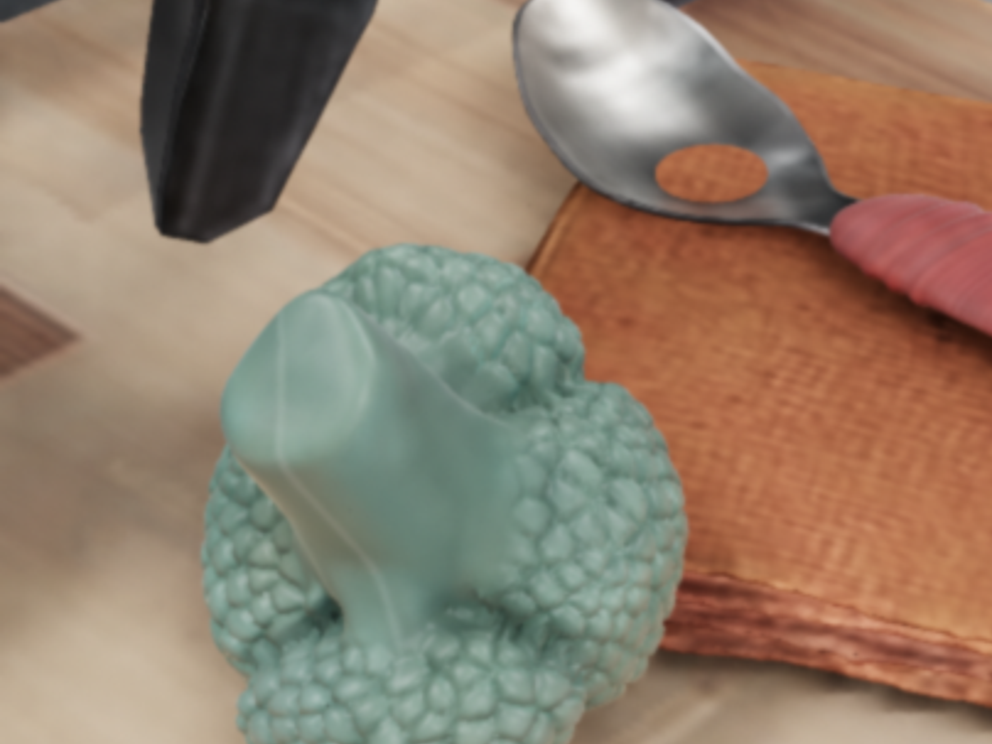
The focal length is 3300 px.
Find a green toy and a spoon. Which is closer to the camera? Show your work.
Green toy: pixel (433, 583), depth ≈ 30.2 cm
Spoon: pixel (588, 77), depth ≈ 40.1 cm
Depths: 30.2 < 40.1
Answer: green toy
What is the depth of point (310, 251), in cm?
39.5
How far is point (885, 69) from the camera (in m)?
0.44
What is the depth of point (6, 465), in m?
0.36
